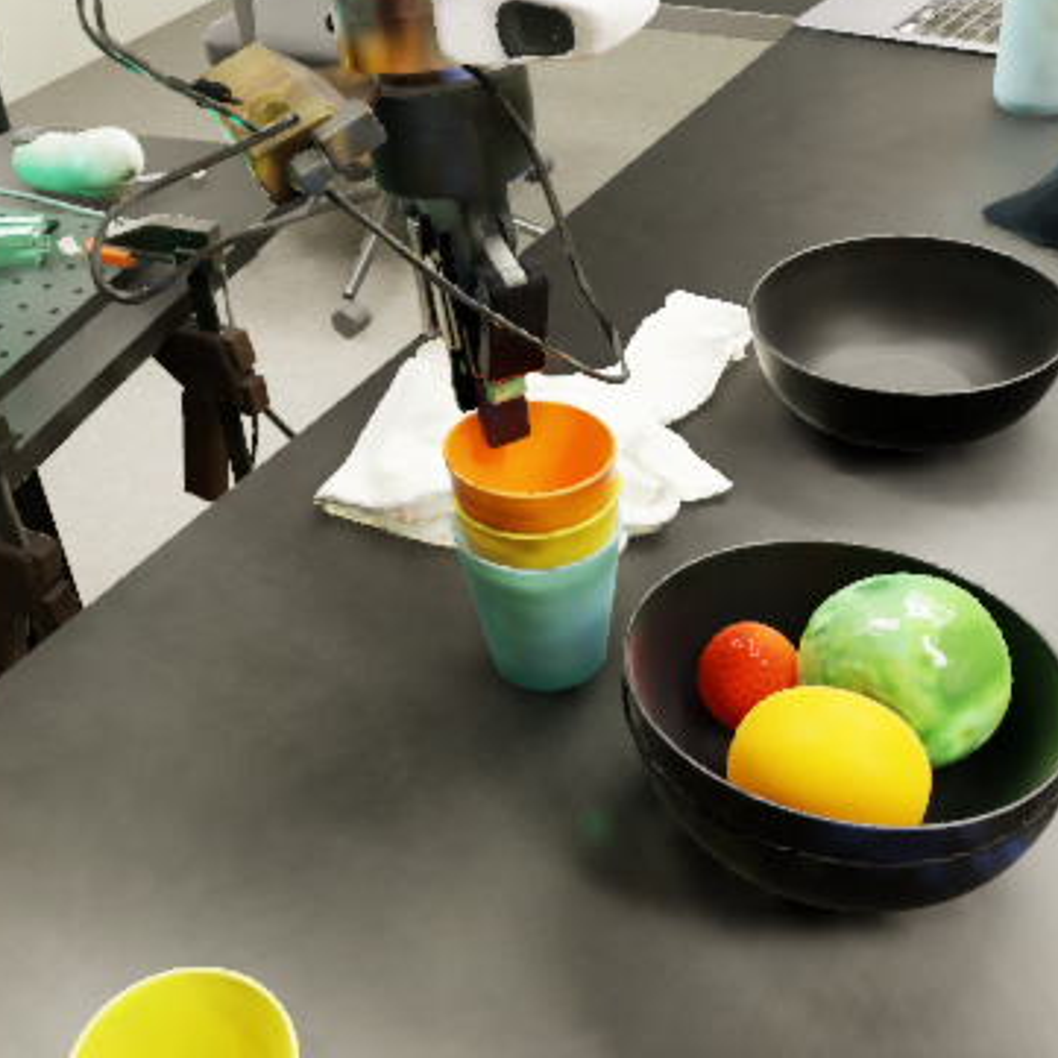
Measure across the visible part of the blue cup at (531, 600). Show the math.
Actual size ≈ 6.3 cm
Edge pixels: (475, 603), (612, 598)
Size in pixels = sqrt((612 - 475)^2 + (603 - 598)^2) = 137 px
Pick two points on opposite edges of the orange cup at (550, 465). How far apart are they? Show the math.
Actual size ≈ 7.4 cm
Edge pixels: (446, 465), (615, 465)
Size in pixels = 615 - 446 = 169 px
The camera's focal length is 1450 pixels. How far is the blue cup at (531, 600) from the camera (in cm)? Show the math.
Distance = focal length * actual size / size in pixels = 1450 * 6.3 / 137 = 66.7 cm
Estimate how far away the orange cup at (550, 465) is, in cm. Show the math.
Distance = focal length * actual size / size in pixels = 1450 * 7.4 / 169 = 63.5 cm
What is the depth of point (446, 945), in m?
0.59
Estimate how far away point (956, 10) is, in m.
1.30
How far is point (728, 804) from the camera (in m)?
0.53
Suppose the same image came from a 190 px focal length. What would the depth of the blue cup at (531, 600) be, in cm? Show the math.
Distance = focal length * actual size / size in pixels = 190 * 6.3 / 137 = 8.7 cm
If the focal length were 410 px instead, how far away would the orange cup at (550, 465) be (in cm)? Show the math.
Distance = focal length * actual size / size in pixels = 410 * 7.4 / 169 = 18.0 cm
